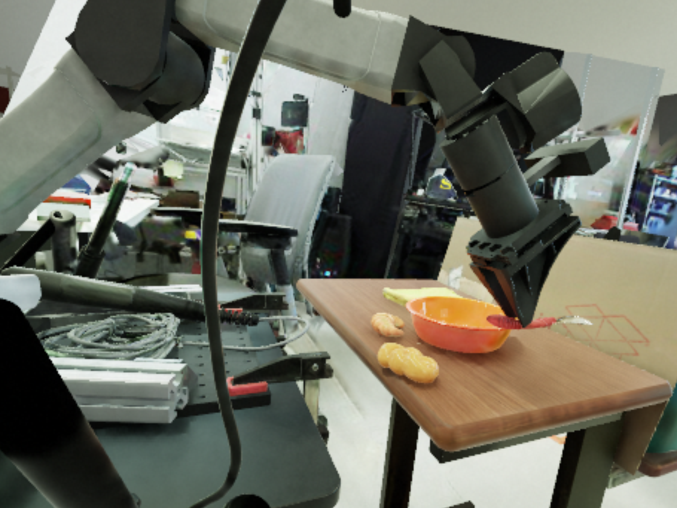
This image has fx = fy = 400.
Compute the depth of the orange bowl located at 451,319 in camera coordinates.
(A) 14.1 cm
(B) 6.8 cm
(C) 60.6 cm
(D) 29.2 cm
(C) 60.6 cm
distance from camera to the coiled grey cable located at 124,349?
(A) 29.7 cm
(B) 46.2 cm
(B) 46.2 cm
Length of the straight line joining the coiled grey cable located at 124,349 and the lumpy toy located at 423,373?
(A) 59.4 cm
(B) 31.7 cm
(B) 31.7 cm
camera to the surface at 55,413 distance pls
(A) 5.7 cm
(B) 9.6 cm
(B) 9.6 cm
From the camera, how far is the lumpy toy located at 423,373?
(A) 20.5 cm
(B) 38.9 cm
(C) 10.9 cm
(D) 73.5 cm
(B) 38.9 cm
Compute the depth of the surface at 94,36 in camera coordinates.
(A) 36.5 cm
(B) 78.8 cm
(A) 36.5 cm
